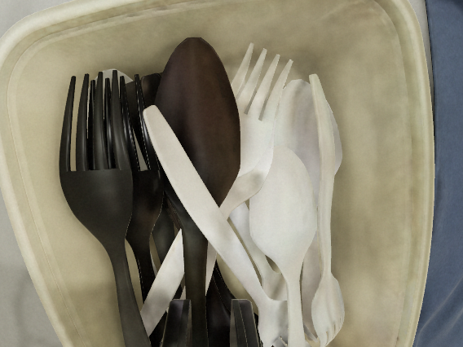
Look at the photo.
The lateral and vertical move bringing the gripper in line with the white plastic fork located at [254, 146] is 1 inch right and 2 inches up.
In this image, the depth of the black plastic fork located at [105, 191] is roughly 4 inches.
Going by the hand-eye camera, the hand must shift toward the white plastic spoon located at [291, 226] up.
The vertical component of the black plastic fork located at [105, 191]'s offset from the gripper axis, in the wrist image, is 2 inches up.
